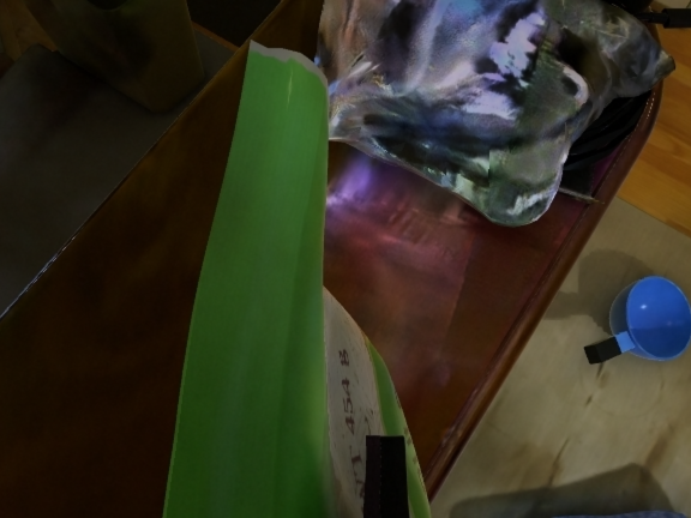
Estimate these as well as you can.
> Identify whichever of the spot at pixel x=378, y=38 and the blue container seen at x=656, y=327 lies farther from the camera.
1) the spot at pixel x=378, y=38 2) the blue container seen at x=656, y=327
2
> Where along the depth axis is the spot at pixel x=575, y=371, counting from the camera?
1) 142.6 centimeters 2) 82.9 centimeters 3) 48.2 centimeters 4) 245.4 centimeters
3
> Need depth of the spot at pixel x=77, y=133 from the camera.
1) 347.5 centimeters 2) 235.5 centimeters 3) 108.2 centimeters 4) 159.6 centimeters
3
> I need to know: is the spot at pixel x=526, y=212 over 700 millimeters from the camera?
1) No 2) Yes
1
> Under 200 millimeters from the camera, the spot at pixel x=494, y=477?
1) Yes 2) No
2
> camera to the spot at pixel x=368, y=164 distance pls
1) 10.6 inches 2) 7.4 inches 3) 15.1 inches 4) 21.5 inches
3
